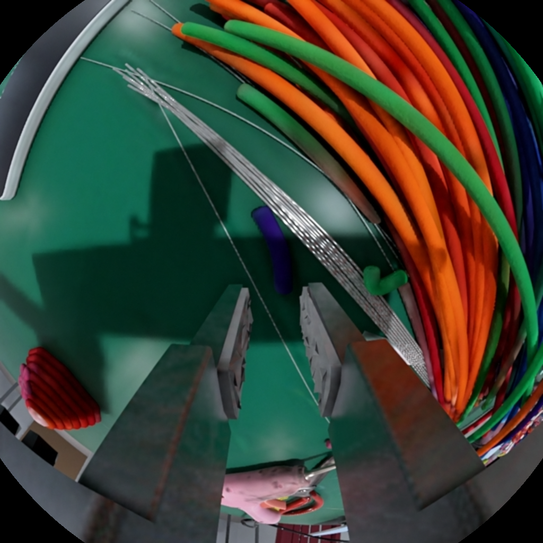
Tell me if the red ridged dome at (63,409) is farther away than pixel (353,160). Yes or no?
yes
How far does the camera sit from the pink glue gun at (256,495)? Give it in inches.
Measured from the camera, the pink glue gun at (256,495) is 4.4 inches away.
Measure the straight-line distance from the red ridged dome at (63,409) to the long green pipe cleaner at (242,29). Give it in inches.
The straight-line distance between the red ridged dome at (63,409) and the long green pipe cleaner at (242,29) is 8.9 inches.
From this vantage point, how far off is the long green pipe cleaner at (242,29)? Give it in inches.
In camera coordinates, the long green pipe cleaner at (242,29) has a depth of 1.7 inches.
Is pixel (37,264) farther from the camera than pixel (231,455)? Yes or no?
no
